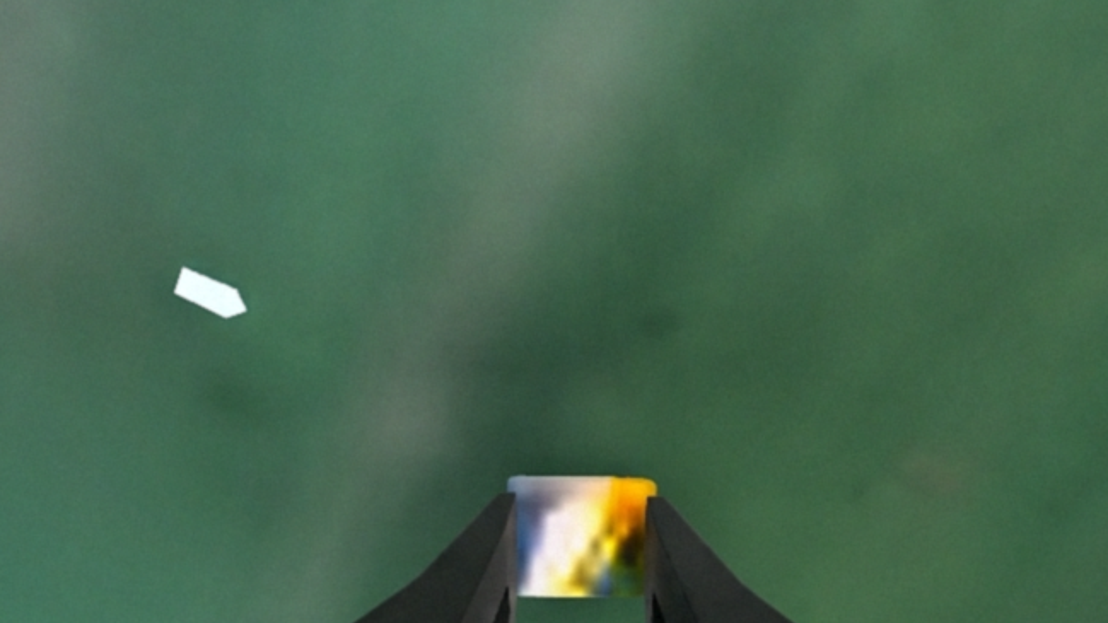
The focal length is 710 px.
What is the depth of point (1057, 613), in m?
0.151
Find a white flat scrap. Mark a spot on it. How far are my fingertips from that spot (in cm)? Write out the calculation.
Where the fingertips would meet: pixel (581, 525), depth: about 11.6 cm
White flat scrap: pixel (207, 289), depth: about 13.0 cm
Forward = object depth - fingertip depth = 13.0 - 11.6 = 1.4 cm
Right of the fingertips: about -6.8 cm
Down from the fingertips: about -3.9 cm
Distance = sqrt(forward^2 + right^2 + down^2) = sqrt(1.4^2 + (-6.8)^2 + (-3.9)^2) = 8.0 cm
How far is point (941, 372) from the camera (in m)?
0.135
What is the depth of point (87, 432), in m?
0.141
